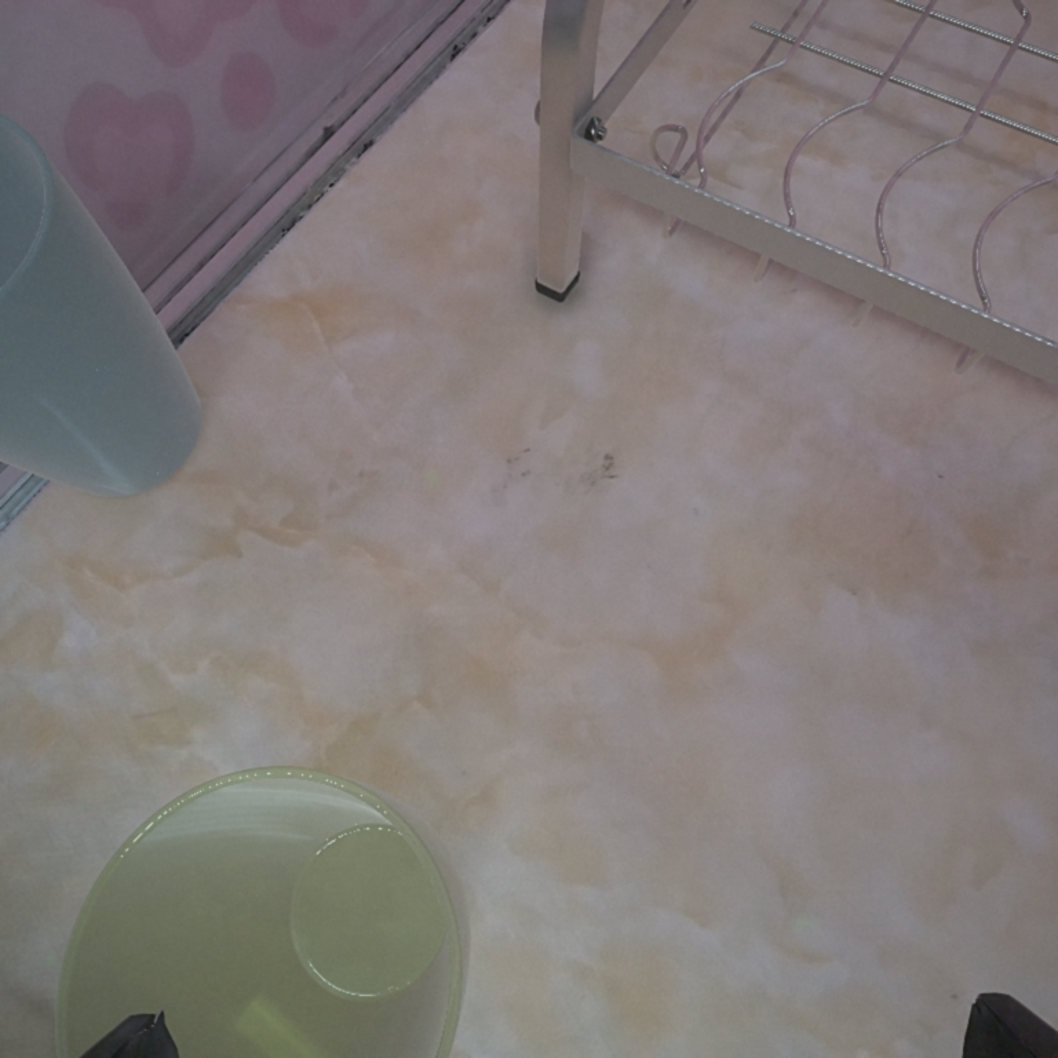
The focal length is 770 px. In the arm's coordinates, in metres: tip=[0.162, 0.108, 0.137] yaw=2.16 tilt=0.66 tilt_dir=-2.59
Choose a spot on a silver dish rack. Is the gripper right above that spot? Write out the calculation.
Silver dish rack: pixel (566, 72)
Going straight down, the gripper lands at: (555, 889)
Offset right in the picture ≈ 0.012 m
Offset up in the picture ≈ 0.217 m
Picture right, in the arm's axes = (cos(yaw), sin(yaw)) = (cos(2.16), sin(2.16)) = (-0.556, 0.831)
Picture up, in the arm's axes = (-sin(yaw), cos(yaw)) = (-0.831, -0.556)
Move = offset right × picture right + offset up × picture up = 0.012 × (-0.556, 0.831) + 0.217 × (-0.831, -0.556) = (-0.187, -0.111) m
Goal = tip + move = (0.162, 0.108) + (-0.187, -0.111) = (-0.025, -0.003) m
Length of the move = √((-0.187)² + (-0.111)²) = 0.217 m
Lined up (within 0.02 m)? 0.217 ≥ 0.02, so no
